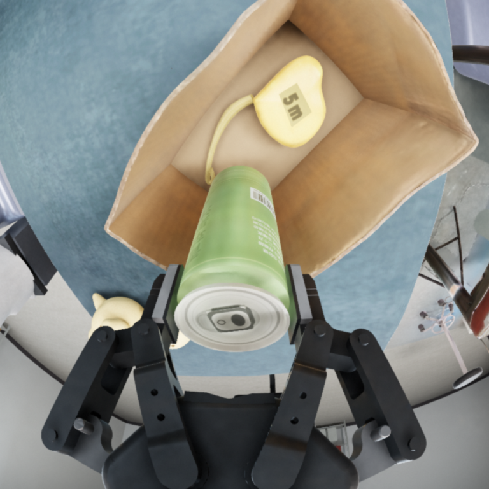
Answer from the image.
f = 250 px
the green drink can grip opening - 2 inches
farther from viewpoint the yellow tape measure vs the green drink can - the yellow tape measure
